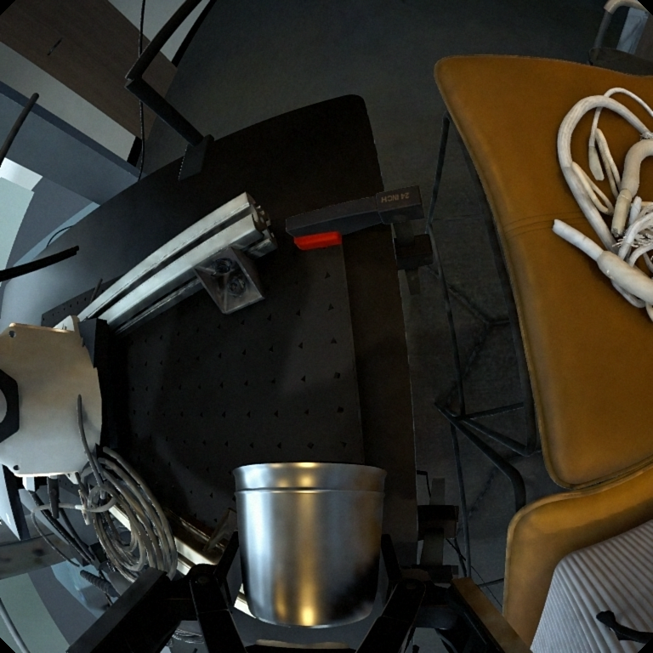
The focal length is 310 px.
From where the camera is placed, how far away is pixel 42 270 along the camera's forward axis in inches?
17.70

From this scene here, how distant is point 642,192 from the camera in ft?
0.611

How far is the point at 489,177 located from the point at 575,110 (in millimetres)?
141

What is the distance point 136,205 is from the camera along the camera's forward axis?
0.351m

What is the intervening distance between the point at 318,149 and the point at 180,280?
0.179m

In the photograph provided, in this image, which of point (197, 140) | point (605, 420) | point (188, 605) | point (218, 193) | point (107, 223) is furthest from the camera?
point (107, 223)

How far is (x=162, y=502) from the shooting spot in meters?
0.243

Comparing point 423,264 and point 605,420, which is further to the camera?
point 423,264

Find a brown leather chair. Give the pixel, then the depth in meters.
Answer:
(576,364), 0.190 meters

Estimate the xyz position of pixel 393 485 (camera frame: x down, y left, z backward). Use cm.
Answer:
(11.7, -4.9, -20.6)

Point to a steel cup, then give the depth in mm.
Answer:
(290,564), 93 mm

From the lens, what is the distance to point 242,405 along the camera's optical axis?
9.51 inches

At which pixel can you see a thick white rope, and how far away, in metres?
[631, 278], 0.161 metres

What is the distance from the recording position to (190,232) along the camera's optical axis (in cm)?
23.5

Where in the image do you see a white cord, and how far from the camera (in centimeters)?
(592, 157), 20.1 centimeters

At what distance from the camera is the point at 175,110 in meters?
0.273

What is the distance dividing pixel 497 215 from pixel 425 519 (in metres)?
0.288

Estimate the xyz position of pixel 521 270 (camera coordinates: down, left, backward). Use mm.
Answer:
(-48, -169, -230)

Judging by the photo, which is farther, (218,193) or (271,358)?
(218,193)

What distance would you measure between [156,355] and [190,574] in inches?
9.13

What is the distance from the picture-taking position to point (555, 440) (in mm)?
182
